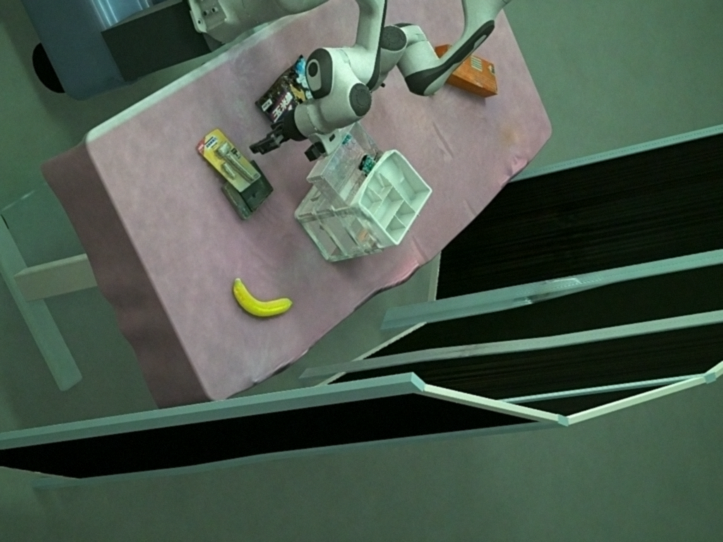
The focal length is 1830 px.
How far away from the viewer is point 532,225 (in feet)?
18.200

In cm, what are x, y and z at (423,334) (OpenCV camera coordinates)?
(18.8, 19.3, 551.4)

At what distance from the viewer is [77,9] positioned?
467.0cm

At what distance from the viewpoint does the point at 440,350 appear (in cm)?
517.5

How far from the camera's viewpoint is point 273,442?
395.9cm

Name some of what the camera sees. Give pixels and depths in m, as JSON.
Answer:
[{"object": "yellow banana", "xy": [255, 306], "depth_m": 4.373}, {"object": "black partition", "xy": [594, 264], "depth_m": 5.323}, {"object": "yellow blister package", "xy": [225, 150], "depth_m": 4.378}, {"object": "dark flat box", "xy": [246, 207], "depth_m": 4.417}]

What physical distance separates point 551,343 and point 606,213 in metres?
0.654

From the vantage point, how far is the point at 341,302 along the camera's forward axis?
4.634m

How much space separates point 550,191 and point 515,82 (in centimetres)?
40.8

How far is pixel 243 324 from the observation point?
4376mm

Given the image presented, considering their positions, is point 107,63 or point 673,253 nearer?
point 107,63

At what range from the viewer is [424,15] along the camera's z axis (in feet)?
16.550

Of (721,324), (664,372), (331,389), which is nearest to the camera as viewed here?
(331,389)

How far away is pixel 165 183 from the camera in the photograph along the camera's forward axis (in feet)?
13.987

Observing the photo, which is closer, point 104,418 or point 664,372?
point 104,418

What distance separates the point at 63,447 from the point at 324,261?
2.834ft

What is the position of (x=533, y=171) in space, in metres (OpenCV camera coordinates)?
(0.527, -0.306, 5.609)

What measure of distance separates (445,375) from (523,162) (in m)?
0.735
